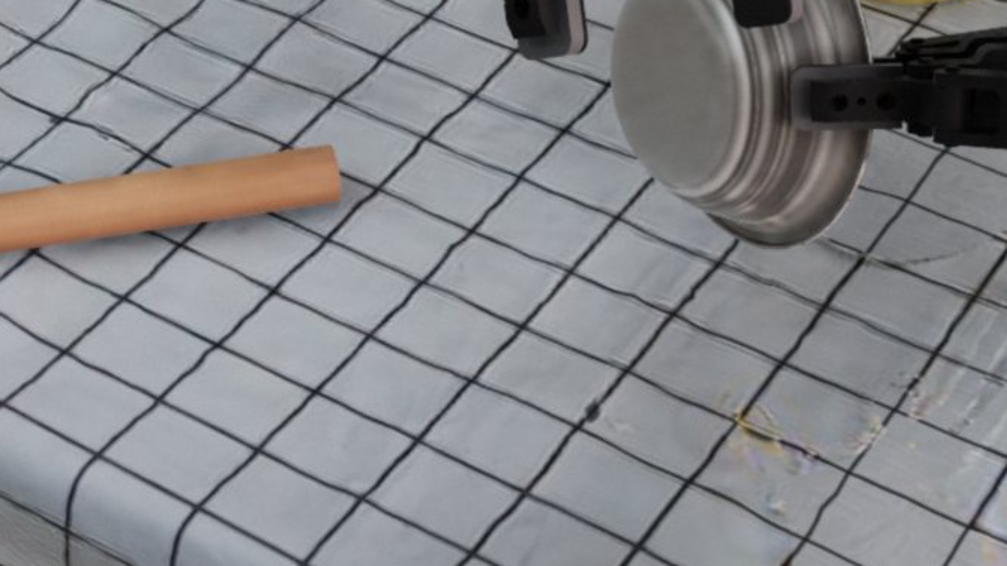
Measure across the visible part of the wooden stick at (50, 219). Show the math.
Real span ≈ 2.4 cm
Endpoints: (45, 186), (54, 244)
Span in pixels = √((54 − 45)² + (244 − 186)²) = 59 px
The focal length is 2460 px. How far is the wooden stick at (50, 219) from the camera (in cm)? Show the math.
Distance from the camera = focal length × real span / span in pixels = 2460 × 2.4 / 59 = 100.1 cm
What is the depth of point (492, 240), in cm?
102.0
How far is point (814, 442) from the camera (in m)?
0.930
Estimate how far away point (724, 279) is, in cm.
99.8
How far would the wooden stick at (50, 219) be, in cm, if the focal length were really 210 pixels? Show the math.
Distance from the camera = focal length × real span / span in pixels = 210 × 2.4 / 59 = 8.5 cm
